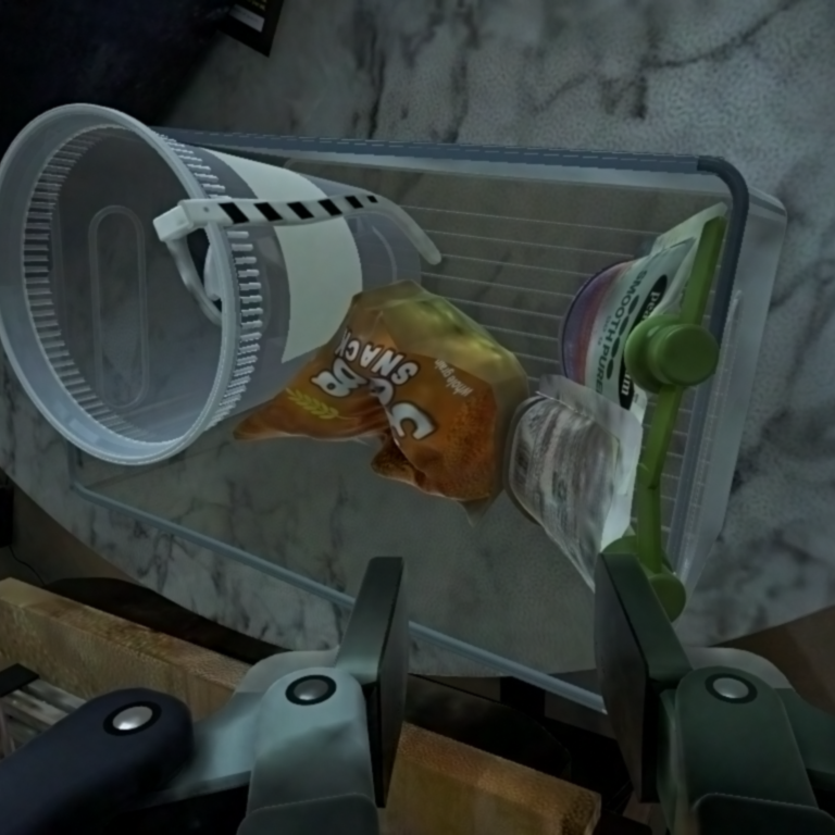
tool tip to the pouch at pixel column 590, row 444 ... 0.097 m.
the orange snack bag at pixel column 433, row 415 left-right relation to gripper ... Left.
pixel column 612, row 327 alignment move from the tool axis ... Right: 0.038 m, then up: 0.038 m.
pixel column 541, row 792 left-right relation to gripper ... Right.
forward gripper travel left to the orange snack bag ... 0.140 m.
Vertical direction from the tool axis to pixel column 541, row 792 in wrist view ... Down.
